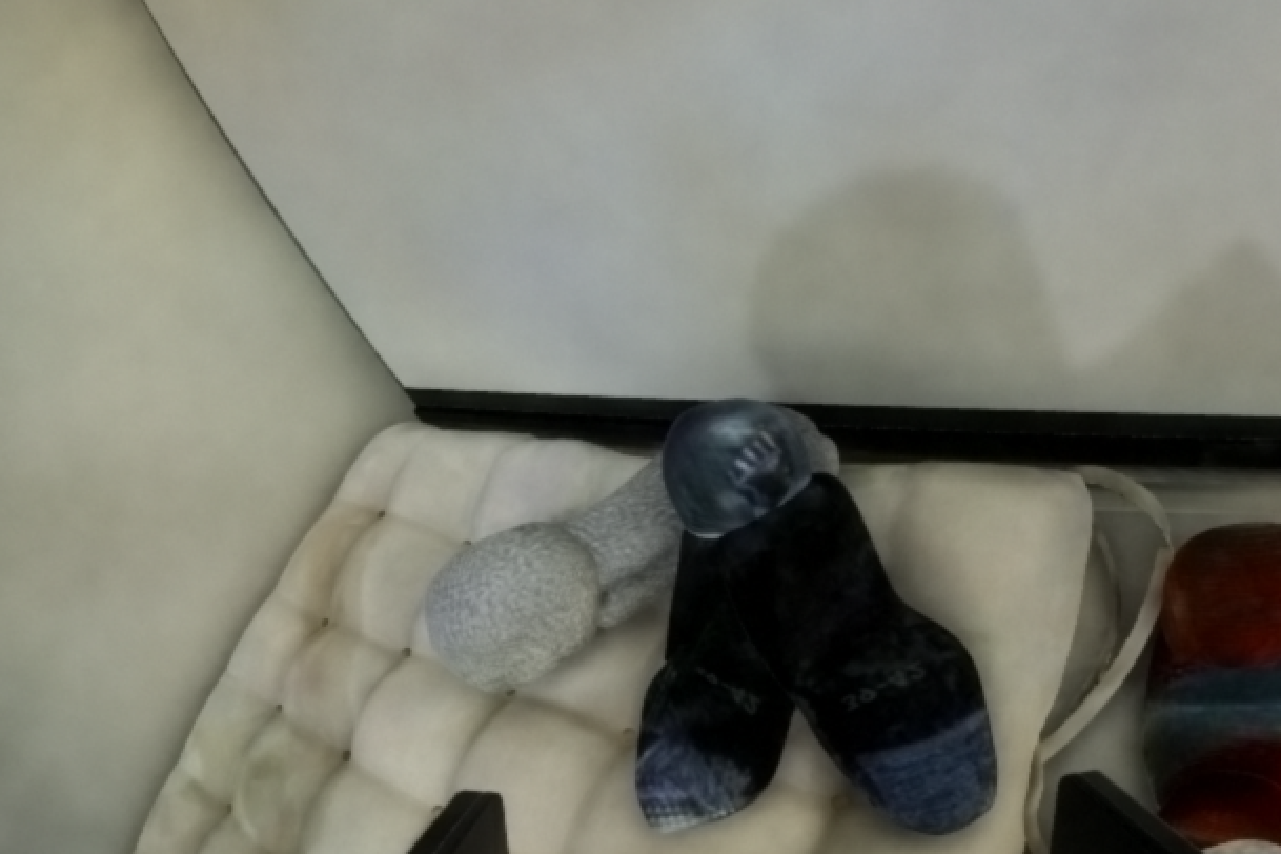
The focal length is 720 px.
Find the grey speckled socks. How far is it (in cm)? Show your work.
Pixel: (611, 560)
Endpoints: (533, 522), (589, 641)
Size in pixels = √((589 - 533)² + (641 - 522)²) = 132 px
Actual size ≈ 5.2 cm
Depth = focal length × actual size / size in pixels = 720 × 5.2 / 132 = 28.4 cm
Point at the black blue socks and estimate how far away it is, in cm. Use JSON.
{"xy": [882, 674], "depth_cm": 20.5}
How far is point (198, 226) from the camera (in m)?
0.34
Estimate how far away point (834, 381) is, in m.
0.30
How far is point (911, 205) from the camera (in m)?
0.23
